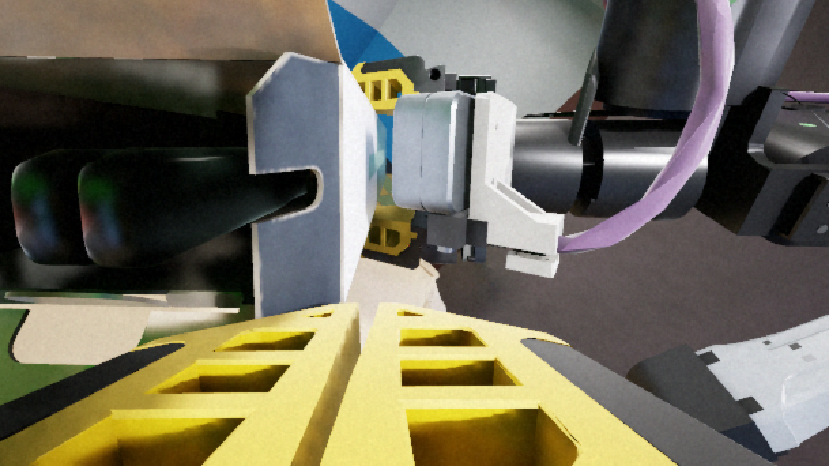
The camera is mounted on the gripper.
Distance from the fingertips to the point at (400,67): 0.14 metres.
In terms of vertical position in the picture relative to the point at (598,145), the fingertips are further down.
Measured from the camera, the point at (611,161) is 0.17 metres away.
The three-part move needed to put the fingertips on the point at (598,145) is 0.11 metres to the right, 0.03 metres up and 0.11 metres forward.
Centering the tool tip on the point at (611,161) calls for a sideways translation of 0.11 metres to the right.
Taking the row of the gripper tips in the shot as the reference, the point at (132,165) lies above it.
